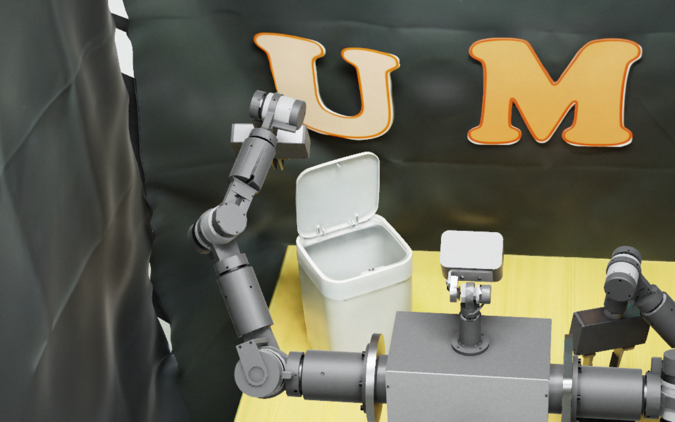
**Is pixel (x=635, y=390) less than 5.5 metres out from the lens?**
Yep

**Checking: how far is pixel (x=310, y=411) from my camera right now in m?**
3.22 metres

**Hey, which is nearer the camera, pixel (x=525, y=333) or pixel (x=217, y=47)?**
Pixel (x=525, y=333)

